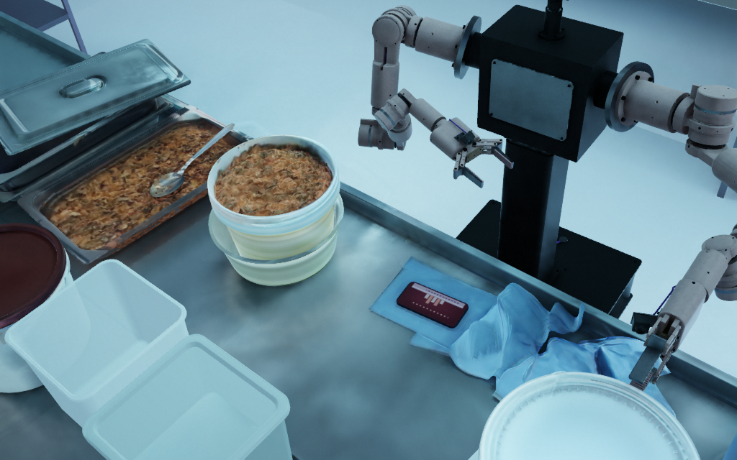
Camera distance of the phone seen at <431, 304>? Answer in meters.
1.59 m
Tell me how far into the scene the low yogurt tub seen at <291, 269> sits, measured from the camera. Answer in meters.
1.62 m
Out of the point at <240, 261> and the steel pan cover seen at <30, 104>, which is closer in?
the point at <240, 261>
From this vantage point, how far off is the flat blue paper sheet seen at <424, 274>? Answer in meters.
1.66 m
